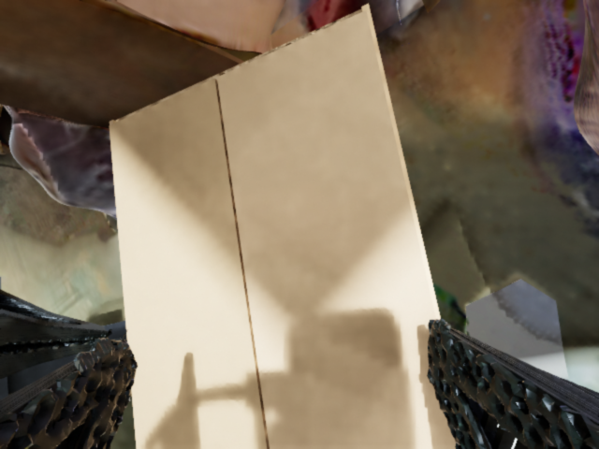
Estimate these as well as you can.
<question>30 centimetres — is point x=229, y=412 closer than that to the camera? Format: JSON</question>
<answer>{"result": true}</answer>
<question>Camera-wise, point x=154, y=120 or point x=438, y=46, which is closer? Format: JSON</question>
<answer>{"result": "point x=154, y=120"}</answer>
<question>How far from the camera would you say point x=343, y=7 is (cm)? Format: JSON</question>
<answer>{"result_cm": 32.9}</answer>
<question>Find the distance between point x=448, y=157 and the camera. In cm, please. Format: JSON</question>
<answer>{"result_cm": 34.6}</answer>
